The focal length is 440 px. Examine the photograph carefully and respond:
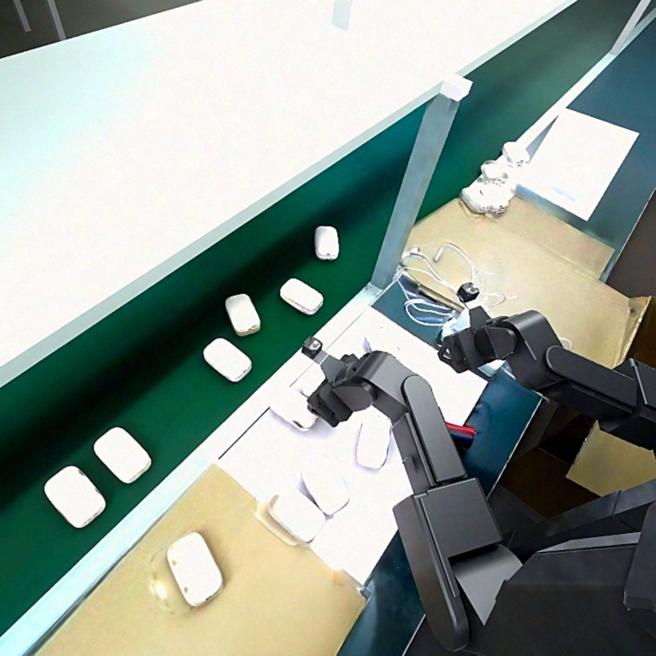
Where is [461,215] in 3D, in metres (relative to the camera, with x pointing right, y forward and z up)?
(0.381, 1.265, 0.320)

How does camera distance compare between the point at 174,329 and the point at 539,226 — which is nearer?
the point at 174,329

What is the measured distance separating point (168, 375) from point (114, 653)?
443 millimetres

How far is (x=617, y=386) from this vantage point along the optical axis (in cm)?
63.6

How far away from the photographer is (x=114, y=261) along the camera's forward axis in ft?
1.304

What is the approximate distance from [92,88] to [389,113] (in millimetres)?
377

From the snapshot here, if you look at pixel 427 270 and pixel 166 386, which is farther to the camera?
pixel 427 270

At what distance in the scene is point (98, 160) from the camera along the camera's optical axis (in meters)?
0.471

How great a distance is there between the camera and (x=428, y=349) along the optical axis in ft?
3.247

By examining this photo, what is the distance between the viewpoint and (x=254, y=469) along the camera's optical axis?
2.597 feet

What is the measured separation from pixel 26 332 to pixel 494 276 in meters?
1.033

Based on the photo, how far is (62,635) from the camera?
2.046 ft

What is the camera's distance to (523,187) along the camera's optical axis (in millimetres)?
1394

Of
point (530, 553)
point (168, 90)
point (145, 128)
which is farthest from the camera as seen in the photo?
point (530, 553)

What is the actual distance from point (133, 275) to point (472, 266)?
93.6 centimetres

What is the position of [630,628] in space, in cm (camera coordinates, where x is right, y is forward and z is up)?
(20.2, 29.7, -20.1)

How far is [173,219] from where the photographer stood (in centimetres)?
43.7
